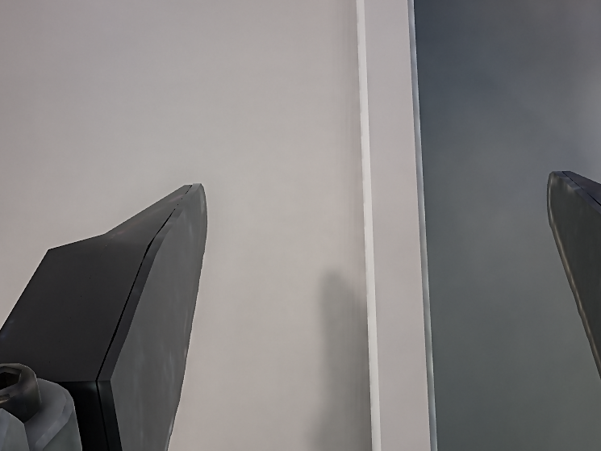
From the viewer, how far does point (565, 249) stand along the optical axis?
0.127m

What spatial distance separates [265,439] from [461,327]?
6.39 inches

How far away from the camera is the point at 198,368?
0.590 feet

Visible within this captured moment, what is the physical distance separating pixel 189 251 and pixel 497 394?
8.61 inches

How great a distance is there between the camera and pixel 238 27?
0.198 meters

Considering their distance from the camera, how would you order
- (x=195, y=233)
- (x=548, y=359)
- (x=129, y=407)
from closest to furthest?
1. (x=129, y=407)
2. (x=195, y=233)
3. (x=548, y=359)

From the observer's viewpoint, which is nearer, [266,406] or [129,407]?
[129,407]

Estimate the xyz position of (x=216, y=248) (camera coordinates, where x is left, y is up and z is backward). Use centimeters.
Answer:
(1.6, -0.5, -18.6)

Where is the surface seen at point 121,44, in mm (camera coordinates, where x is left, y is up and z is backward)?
(37, 38, -198)

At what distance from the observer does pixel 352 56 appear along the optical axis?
0.638 ft

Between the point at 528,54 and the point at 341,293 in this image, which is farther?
the point at 528,54

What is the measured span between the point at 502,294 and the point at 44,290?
9.89 inches

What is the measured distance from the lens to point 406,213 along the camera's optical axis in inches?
4.85

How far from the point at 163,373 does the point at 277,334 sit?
0.078 meters

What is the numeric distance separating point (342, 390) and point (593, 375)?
169 millimetres

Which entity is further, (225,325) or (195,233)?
(225,325)

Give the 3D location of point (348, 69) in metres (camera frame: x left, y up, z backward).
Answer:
(-0.010, 0.032, -0.194)

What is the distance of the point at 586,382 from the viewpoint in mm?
318

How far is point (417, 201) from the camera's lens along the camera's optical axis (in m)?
0.124

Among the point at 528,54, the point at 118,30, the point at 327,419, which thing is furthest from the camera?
the point at 528,54

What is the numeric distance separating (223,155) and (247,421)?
0.053 metres

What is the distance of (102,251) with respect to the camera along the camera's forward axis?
0.103m

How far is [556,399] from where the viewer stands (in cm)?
31.8
